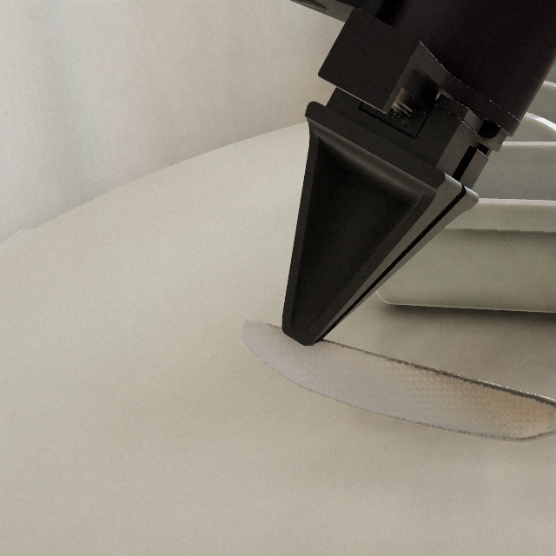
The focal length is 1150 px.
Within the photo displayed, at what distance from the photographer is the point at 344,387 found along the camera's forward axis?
1.268 feet

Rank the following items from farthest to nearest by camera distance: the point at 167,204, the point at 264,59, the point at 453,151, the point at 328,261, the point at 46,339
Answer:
the point at 264,59 → the point at 167,204 → the point at 46,339 → the point at 328,261 → the point at 453,151

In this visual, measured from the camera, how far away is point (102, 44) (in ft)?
2.852

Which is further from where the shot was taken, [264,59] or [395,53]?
[264,59]

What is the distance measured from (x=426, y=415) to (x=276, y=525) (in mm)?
65

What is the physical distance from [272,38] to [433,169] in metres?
0.638

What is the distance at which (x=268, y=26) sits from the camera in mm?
954

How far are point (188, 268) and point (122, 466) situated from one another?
0.687ft

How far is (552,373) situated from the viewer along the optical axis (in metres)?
0.464

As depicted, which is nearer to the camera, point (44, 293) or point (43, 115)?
point (44, 293)

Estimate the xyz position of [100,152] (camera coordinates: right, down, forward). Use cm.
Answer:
(-13.5, -9.5, 87.6)

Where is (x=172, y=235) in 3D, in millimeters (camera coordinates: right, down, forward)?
(-64, -25, 697)

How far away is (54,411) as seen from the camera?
0.501m

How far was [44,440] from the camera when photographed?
478mm

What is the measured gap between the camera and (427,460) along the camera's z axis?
0.418 meters

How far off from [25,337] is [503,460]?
27.3 cm

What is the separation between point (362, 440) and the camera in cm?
43.9

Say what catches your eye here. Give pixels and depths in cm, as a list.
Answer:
- silver knife (523, 411): 36.7 cm
